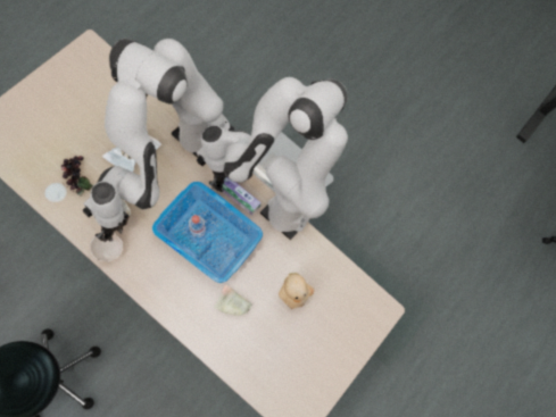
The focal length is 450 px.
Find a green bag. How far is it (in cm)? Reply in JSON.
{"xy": [230, 307], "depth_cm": 174.0}
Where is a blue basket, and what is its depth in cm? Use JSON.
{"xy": [204, 267], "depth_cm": 167.5}
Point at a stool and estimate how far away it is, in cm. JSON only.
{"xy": [18, 389], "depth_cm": 182.4}
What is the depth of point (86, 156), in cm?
180.7
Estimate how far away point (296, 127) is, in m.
1.249
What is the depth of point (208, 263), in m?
1.784
